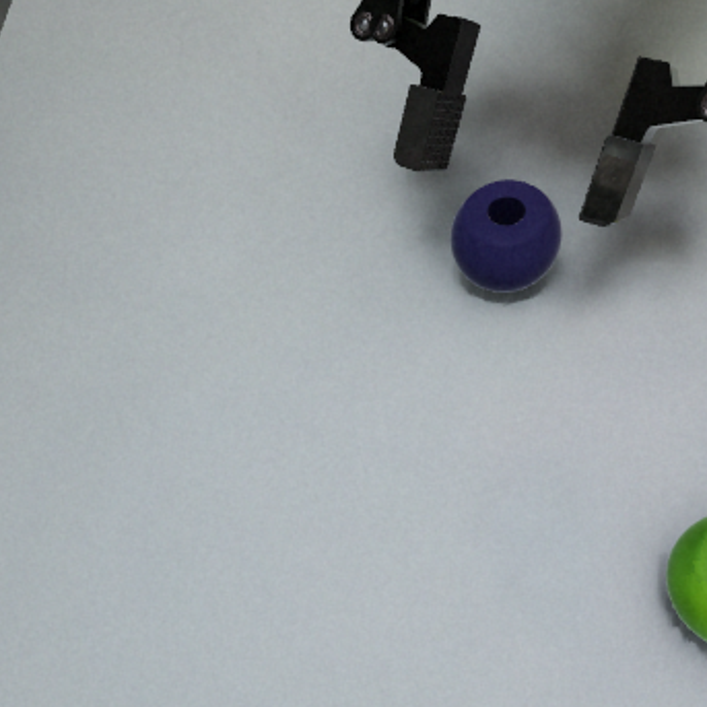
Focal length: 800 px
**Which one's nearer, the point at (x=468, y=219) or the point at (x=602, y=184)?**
the point at (x=602, y=184)

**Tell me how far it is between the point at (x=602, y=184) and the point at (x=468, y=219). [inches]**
1.5 in

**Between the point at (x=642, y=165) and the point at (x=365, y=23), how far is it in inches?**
2.8 in

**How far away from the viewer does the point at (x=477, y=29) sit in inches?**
7.7 in

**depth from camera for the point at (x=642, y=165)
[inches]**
7.1 in

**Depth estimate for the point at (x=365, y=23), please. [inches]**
7.7 in

